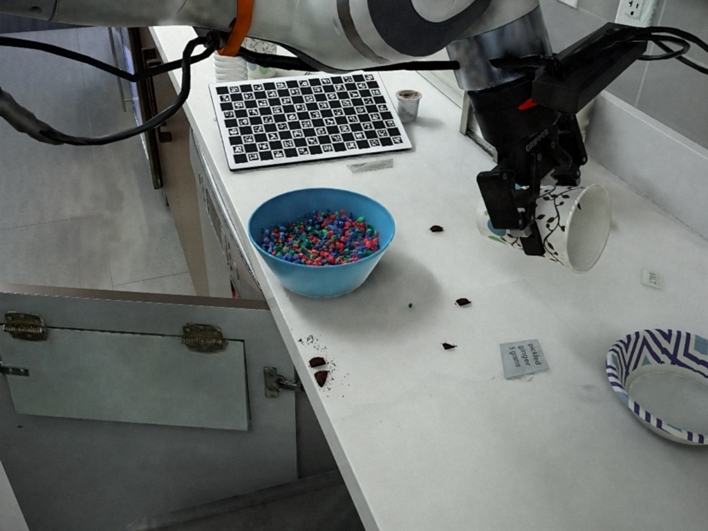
* **the blue bowl seen at (314, 282) camera depth:** 0.77 m.
* **the spot at pixel (348, 267) observed depth:** 0.75 m.
* **proximity winner the spot at pixel (624, 249) vs the patterned cup seen at (559, 227):** The patterned cup seen at (559, 227).
* **depth at the grey printed packet seen at (514, 356):** 0.73 m.
* **closest between the spot at pixel (402, 95) and the spot at pixel (509, 169):** The spot at pixel (509, 169).
